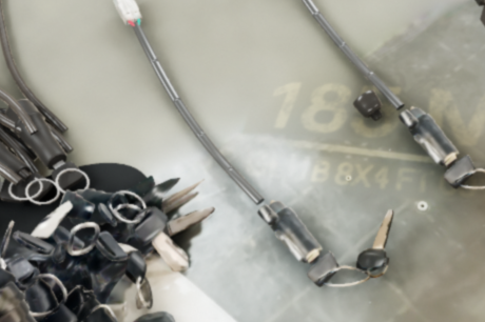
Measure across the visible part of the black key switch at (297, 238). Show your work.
Actual size ≈ 5.1 cm
Endpoints: (269, 205), (315, 259)
Size in pixels = √((315 - 269)² + (259 - 205)²) = 71 px
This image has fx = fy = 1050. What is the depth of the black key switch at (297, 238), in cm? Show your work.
Depth = focal length × actual size / size in pixels = 1050 × 5.1 / 71 = 75.4 cm
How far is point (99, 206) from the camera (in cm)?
69.3
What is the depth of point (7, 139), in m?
0.763
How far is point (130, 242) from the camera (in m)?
0.738
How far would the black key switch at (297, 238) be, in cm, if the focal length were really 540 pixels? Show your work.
Depth = focal length × actual size / size in pixels = 540 × 5.1 / 71 = 38.8 cm
